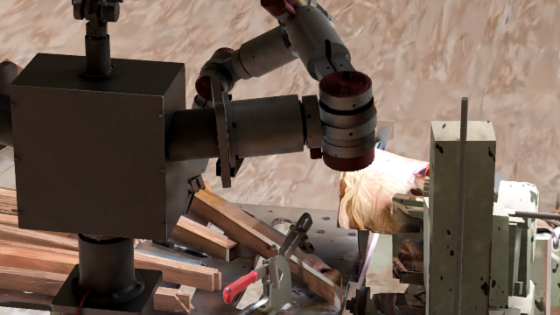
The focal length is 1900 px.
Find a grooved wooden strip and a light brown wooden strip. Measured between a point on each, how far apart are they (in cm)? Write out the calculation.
Grooved wooden strip: at (2, 244), depth ≈ 380.0 cm
Light brown wooden strip: at (189, 229), depth ≈ 387.3 cm
Gap across the image ≈ 37.1 cm
Depth gap = 387.3 - 380.0 = 7.3 cm
Distance = √(gap across the image² + depth gap²) = √(37.1² + 7.3²) = 37.8 cm
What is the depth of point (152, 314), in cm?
356.7
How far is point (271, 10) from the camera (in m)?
3.526
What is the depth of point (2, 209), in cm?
394.7
